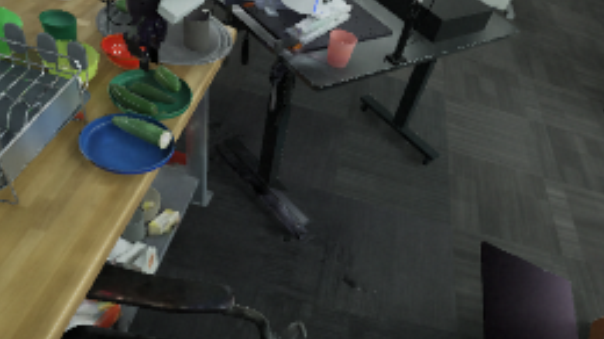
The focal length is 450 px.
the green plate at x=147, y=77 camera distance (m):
1.23
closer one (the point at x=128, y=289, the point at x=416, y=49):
point at x=128, y=289
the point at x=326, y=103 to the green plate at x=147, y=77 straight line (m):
1.57
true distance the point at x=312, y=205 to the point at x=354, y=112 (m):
0.82
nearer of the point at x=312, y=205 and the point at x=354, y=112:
point at x=312, y=205
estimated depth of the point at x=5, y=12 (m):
1.21
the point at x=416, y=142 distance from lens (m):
2.45
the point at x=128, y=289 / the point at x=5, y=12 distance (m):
0.75
